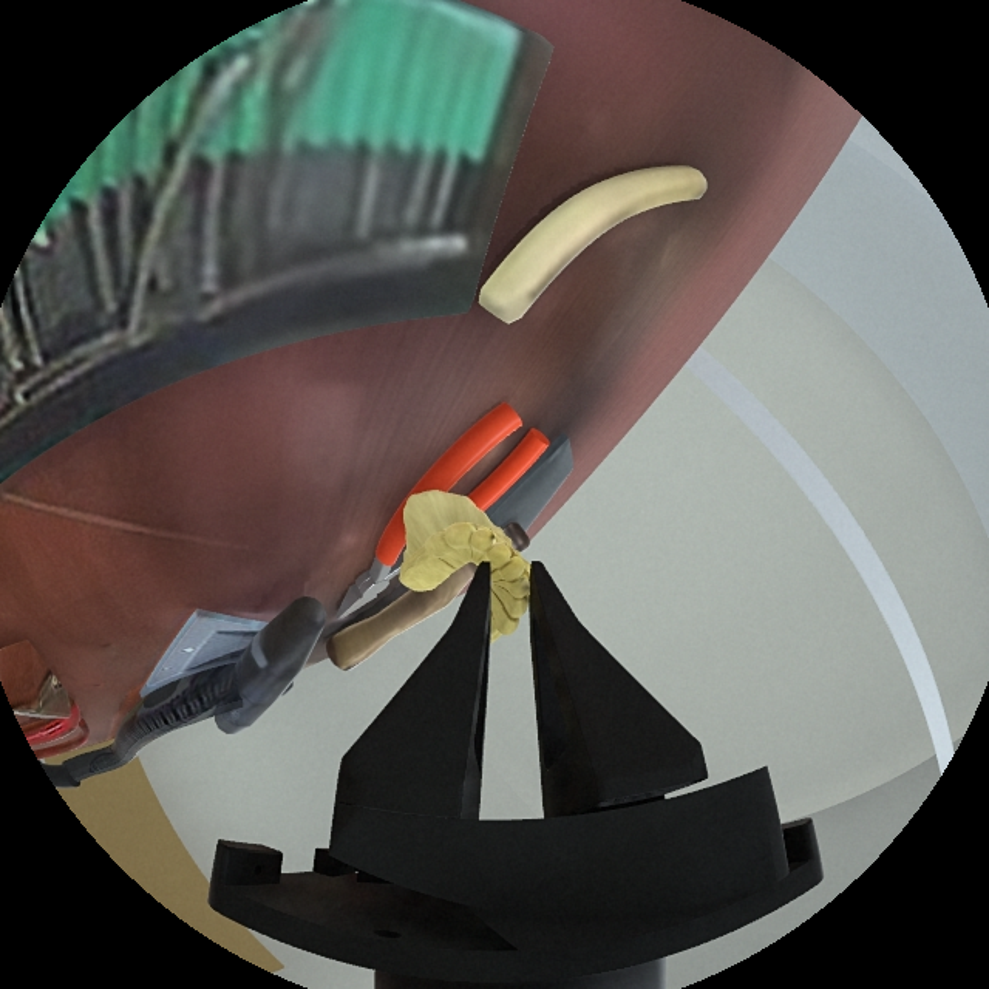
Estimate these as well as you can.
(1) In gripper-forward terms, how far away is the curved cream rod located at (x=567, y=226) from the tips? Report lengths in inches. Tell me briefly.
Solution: Something like 0.5in.
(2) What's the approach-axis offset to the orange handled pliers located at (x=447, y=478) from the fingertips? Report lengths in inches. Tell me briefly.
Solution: Approx. 1.1in.
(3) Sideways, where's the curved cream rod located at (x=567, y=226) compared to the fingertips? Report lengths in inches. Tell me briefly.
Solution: Should be 0.4in right.
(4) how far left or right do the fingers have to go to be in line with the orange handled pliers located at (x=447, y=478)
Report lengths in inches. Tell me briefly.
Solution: About 0.8in left, I think.
